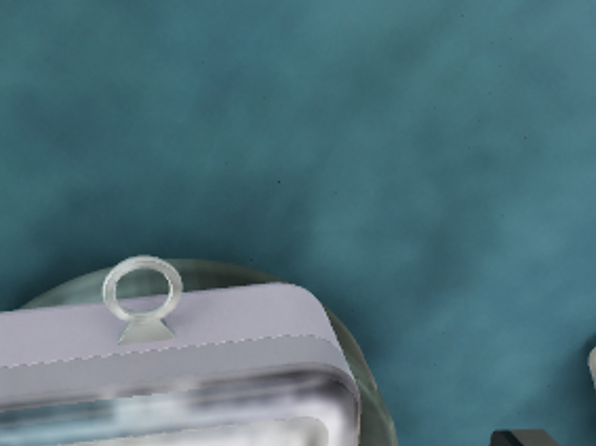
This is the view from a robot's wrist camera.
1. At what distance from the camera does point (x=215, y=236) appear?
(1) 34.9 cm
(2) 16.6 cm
2
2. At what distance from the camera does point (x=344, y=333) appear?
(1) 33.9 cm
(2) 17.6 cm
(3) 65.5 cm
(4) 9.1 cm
2
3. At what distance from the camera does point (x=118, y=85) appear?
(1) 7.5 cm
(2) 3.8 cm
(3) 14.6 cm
3
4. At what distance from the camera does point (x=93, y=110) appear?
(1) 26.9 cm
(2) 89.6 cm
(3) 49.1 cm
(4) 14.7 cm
4
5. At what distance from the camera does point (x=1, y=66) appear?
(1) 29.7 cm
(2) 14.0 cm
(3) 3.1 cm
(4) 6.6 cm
2
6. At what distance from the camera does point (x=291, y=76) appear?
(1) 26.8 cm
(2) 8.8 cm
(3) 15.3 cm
3
